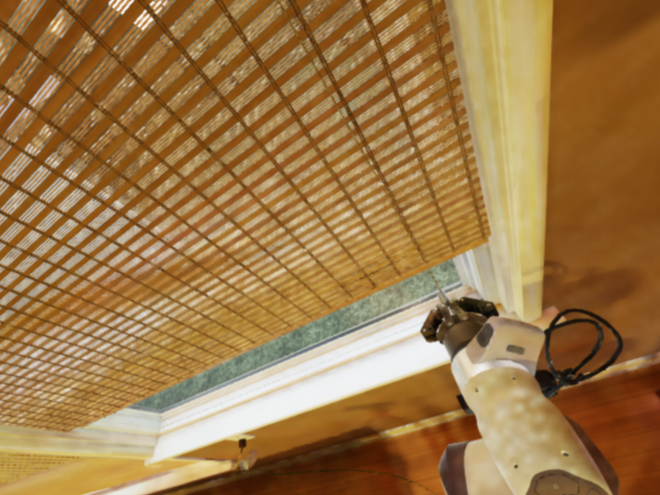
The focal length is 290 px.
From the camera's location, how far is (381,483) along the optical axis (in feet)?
4.995

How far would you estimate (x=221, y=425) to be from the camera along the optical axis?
98.4 cm

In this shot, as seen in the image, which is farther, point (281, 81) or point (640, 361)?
point (640, 361)

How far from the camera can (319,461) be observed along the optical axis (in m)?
1.698

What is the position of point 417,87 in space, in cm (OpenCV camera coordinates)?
(8.6, -17.1, 33.4)

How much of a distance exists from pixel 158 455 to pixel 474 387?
1259mm

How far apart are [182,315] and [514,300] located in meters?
0.739

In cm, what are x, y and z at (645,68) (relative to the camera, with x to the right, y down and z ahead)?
(31.5, -18.4, 35.5)

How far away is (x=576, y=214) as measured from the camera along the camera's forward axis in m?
0.519

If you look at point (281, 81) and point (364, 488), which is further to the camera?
point (364, 488)

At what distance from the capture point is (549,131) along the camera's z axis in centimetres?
38.3

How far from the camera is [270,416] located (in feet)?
3.033

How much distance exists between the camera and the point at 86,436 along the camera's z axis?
86.6cm

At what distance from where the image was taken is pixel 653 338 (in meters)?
1.171

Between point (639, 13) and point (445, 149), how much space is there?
18.0 cm

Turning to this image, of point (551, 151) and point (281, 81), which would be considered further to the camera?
point (551, 151)

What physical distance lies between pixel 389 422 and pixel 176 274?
1.367 meters
